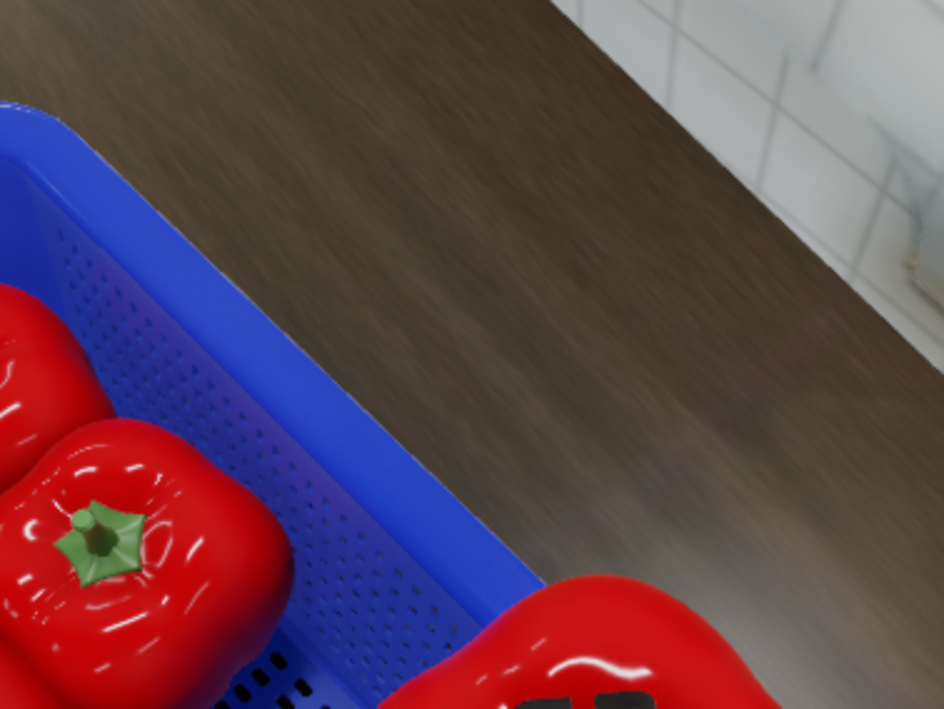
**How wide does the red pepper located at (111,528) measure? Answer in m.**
About 0.077 m

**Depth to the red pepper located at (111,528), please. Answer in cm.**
About 32.5 cm

